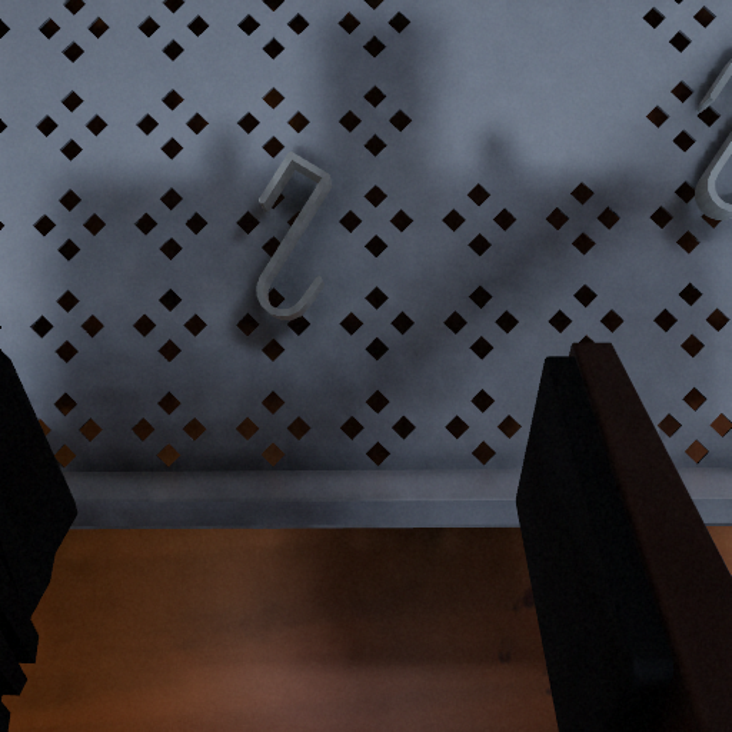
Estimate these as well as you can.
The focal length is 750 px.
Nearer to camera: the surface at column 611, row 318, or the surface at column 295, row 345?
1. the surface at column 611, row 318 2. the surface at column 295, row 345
2
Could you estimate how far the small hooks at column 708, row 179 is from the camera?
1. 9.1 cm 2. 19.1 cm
2
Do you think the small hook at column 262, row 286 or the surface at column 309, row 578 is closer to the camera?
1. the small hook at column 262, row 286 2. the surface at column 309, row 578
1
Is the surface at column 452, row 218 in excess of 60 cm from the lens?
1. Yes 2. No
2
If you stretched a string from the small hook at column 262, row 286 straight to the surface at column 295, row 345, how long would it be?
1.9 cm.
